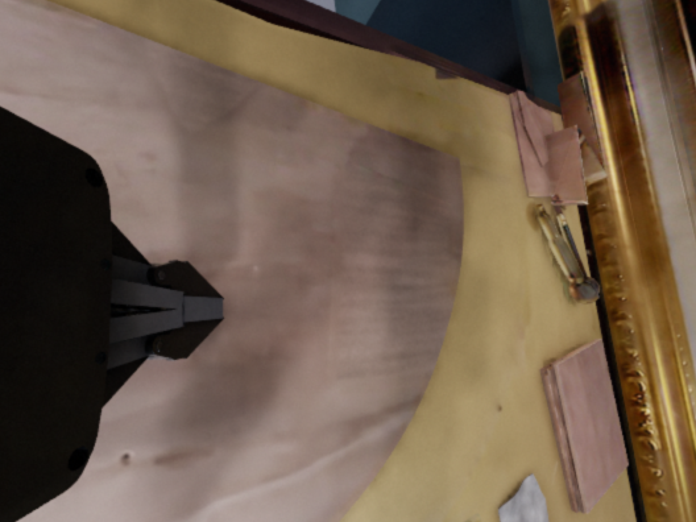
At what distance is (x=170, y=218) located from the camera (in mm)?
165

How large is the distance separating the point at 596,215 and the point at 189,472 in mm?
611

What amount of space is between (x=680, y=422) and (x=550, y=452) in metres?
0.226

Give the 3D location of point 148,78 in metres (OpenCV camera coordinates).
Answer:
(-0.132, -0.117, 0.173)

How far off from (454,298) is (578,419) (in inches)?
9.39

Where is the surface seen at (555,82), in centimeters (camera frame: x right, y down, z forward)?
(41.3, -35.5, 62.1)

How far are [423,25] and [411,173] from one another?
0.789 metres

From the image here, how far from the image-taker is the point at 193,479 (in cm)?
14.5

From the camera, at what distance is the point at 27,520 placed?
0.107 meters

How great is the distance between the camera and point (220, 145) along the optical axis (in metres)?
0.190

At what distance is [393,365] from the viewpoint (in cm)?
23.5

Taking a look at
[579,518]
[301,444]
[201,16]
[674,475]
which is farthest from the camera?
[674,475]

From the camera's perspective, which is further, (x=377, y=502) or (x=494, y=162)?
(x=494, y=162)

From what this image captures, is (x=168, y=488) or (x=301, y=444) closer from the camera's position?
(x=168, y=488)

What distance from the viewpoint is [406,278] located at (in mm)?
259

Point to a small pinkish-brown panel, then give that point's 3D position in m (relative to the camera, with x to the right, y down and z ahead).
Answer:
(588, 442), at (0.294, 0.229, 0.350)

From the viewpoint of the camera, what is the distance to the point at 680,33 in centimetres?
42.8

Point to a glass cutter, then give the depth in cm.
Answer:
[563,260], 39.7 cm

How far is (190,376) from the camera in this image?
0.154 m
